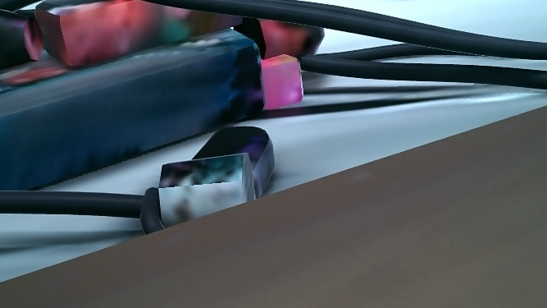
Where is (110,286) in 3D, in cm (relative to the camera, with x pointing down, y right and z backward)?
(2.1, -2.6, -11.5)

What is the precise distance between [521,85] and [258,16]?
7.8 centimetres

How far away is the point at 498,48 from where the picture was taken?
201 millimetres

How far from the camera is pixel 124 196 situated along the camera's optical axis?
0.155 m

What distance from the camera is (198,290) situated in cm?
11.1

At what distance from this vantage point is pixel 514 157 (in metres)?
0.137

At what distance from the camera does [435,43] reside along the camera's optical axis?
201 millimetres

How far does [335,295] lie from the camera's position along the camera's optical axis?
10.6 centimetres

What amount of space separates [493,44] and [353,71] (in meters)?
0.041

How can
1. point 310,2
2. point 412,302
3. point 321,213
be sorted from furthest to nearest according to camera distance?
point 310,2 > point 321,213 > point 412,302

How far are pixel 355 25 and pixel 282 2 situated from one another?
2.2cm

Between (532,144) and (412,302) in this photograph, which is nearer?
(412,302)

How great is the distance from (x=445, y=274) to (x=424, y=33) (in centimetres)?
10.8

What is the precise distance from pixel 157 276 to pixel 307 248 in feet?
0.081

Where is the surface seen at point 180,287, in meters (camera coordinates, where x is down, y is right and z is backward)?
(0.021, -0.014, -0.113)

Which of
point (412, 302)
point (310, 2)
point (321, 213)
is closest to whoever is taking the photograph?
point (412, 302)

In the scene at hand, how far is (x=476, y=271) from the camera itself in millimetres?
107

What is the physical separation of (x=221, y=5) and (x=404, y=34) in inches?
2.03

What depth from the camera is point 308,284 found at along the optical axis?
10.9 centimetres

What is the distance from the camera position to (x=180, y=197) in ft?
0.480

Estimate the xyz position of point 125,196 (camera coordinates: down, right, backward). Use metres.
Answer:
(0.009, -0.032, -0.155)
